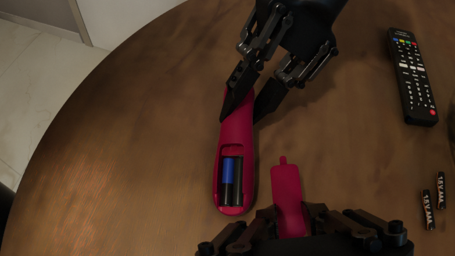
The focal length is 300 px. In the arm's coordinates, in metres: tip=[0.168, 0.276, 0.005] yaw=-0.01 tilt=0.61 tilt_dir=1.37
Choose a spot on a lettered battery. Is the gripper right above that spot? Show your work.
Lettered battery: pixel (427, 199)
Going straight down, the gripper lands at: (280, 222)
Gap right in the image ~ 0.154 m
Gap up in the image ~ 0.002 m
Image right, in the arm's axes = (cos(yaw), sin(yaw)) = (cos(-0.01), sin(-0.01)) = (1.000, -0.010)
Image up, in the arm's axes = (-sin(yaw), cos(yaw)) = (0.010, 1.000)
Move = gap right * image right + gap up * image up = 0.154 * (1.000, -0.010) + 0.002 * (0.010, 1.000) = (0.154, 0.000) m
New position = tip + move = (0.168, 0.276) + (0.154, 0.000) = (0.322, 0.276) m
Length of the move = sqrt(0.154**2 + 0.000**2) = 0.154 m
Lined up (within 0.02 m)? 0.154 >= 0.02, so no
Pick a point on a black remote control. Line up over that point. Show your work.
Black remote control: pixel (411, 58)
Going straight down, the gripper lands at: (280, 222)
Gap right in the image ~ 0.203 m
Gap up in the image ~ 0.198 m
Image right, in the arm's axes = (cos(yaw), sin(yaw)) = (cos(-0.01), sin(-0.01)) = (1.000, -0.010)
Image up, in the arm's axes = (-sin(yaw), cos(yaw)) = (0.010, 1.000)
Move = gap right * image right + gap up * image up = 0.203 * (1.000, -0.010) + 0.198 * (0.010, 1.000) = (0.205, 0.196) m
New position = tip + move = (0.168, 0.276) + (0.205, 0.196) = (0.373, 0.472) m
Length of the move = sqrt(0.205**2 + 0.196**2) = 0.284 m
Lined up to begin with (within 0.02 m)? 0.284 >= 0.02, so no
